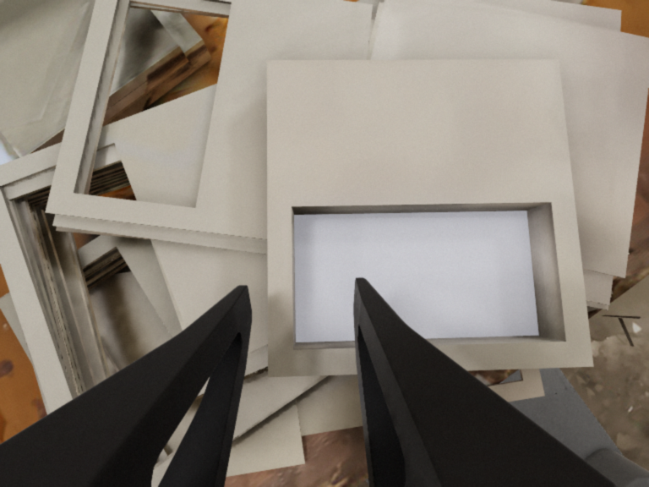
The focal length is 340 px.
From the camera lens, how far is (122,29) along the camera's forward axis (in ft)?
0.515

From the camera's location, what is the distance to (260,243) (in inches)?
5.76

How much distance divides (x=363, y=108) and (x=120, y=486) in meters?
0.130

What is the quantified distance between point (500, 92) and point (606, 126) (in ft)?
0.202

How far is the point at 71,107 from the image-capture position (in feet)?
0.488

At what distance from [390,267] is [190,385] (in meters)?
0.095

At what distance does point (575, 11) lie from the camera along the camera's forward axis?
16.7 cm

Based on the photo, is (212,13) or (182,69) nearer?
(212,13)

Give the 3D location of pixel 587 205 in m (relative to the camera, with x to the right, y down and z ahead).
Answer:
(0.117, -0.017, 0.151)

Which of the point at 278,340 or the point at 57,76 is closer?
the point at 278,340

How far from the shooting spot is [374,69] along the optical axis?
13.6 centimetres

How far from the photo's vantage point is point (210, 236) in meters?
0.146

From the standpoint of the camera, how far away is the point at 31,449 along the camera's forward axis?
0.044 m

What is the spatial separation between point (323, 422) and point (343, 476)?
3.0 centimetres

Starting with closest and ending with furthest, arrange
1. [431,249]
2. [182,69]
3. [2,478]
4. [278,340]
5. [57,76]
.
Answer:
1. [2,478]
2. [278,340]
3. [431,249]
4. [57,76]
5. [182,69]

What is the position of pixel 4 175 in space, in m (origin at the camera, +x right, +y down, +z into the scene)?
(-0.140, -0.030, 0.149)

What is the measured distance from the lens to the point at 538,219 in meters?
0.139
